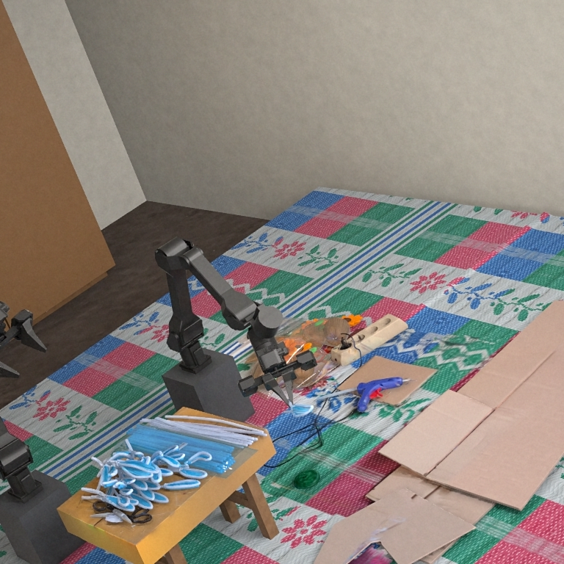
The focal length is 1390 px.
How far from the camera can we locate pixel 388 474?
3233 millimetres

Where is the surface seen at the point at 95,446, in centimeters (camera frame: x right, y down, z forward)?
(-50.9, 44.9, 378.6)

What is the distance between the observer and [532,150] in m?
4.091

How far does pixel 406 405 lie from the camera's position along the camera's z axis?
136.36 inches

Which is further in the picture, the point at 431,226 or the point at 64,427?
the point at 431,226

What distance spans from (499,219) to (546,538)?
5.014ft

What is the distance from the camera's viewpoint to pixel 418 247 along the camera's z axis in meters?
4.208

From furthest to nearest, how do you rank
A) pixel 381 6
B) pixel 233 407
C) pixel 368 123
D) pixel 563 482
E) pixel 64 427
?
pixel 368 123
pixel 381 6
pixel 64 427
pixel 233 407
pixel 563 482

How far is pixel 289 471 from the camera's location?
3377 millimetres

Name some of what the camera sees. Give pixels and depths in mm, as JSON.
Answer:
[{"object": "beige power strip", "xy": [376, 335], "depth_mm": 3750}, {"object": "blue hot glue gun", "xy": [371, 392], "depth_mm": 3528}, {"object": "flattened cardboard box", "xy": [513, 468], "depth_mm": 3062}, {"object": "brown ribbed ornament", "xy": [329, 330], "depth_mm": 3792}]

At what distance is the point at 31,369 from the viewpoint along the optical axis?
484.9cm

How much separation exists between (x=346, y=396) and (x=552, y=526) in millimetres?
840

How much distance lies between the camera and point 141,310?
498.3cm

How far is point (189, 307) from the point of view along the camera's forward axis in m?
3.481

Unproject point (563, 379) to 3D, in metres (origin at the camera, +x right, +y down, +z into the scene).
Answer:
(0.670, 0.231, 3.305)

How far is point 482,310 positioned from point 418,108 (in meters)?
0.871

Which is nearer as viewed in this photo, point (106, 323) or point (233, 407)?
point (233, 407)

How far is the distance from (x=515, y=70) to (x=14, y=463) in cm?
180.4
